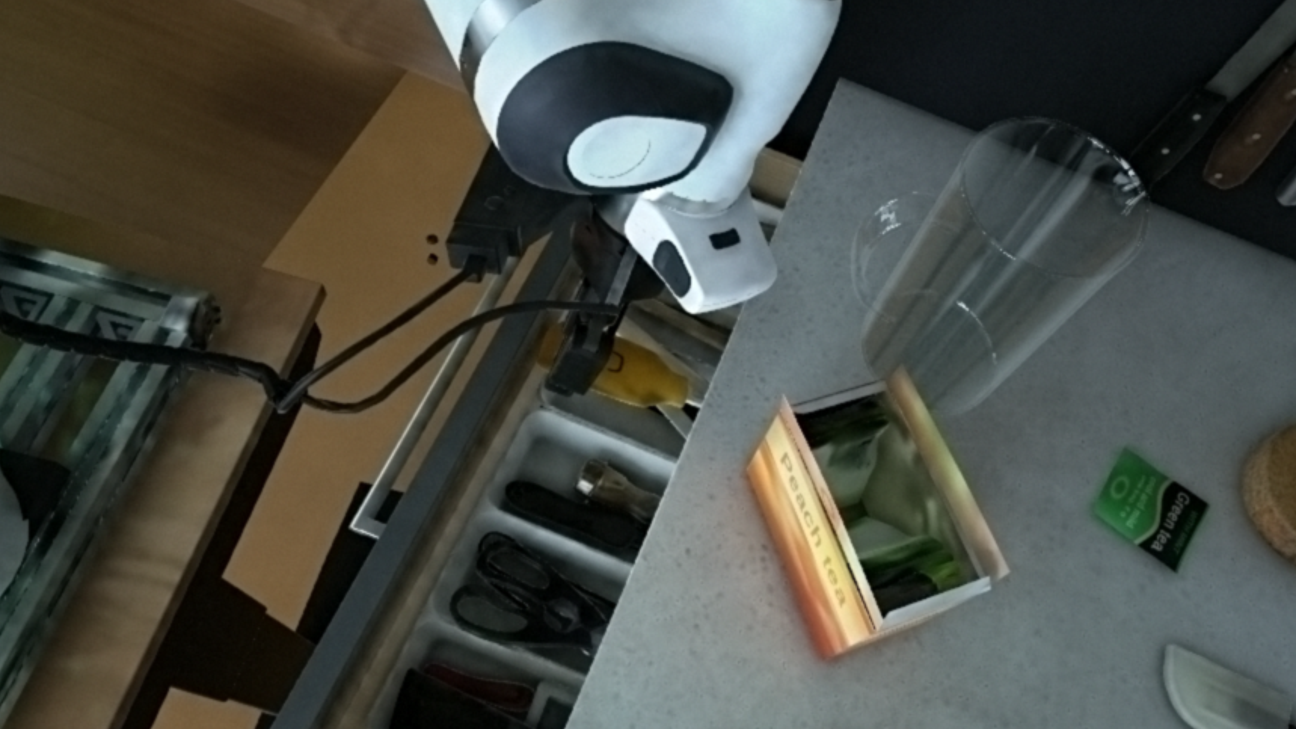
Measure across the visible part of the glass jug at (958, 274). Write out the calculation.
True size ≈ 21.2 cm
Edges: (864, 363), (1101, 142)
Apparent size = √((1101 − 864)² + (363 − 142)²) = 324 px
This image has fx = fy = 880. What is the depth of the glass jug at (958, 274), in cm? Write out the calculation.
Depth = focal length × true size / apparent size = 880 × 21.2 / 324 = 57.6 cm
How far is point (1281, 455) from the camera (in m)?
0.647
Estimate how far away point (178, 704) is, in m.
1.304
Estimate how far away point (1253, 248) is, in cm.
76.7
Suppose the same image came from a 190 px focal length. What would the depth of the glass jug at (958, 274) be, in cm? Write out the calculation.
Depth = focal length × true size / apparent size = 190 × 21.2 / 324 = 12.4 cm
